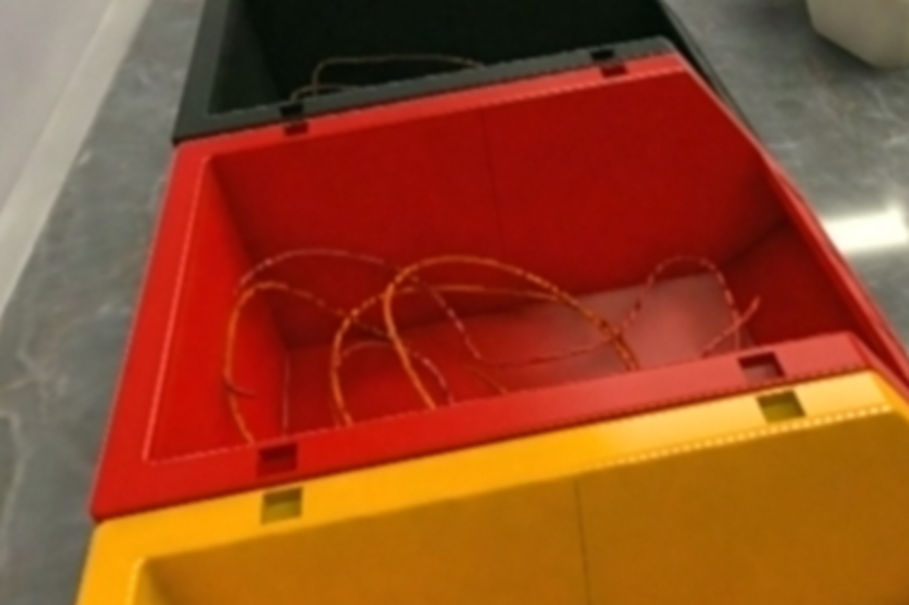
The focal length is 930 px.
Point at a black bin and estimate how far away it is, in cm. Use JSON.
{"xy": [536, 14], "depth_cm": 36.7}
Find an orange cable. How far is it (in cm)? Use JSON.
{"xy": [408, 369], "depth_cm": 23.1}
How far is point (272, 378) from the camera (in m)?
0.268
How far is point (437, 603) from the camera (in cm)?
17.4
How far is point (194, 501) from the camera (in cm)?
16.2
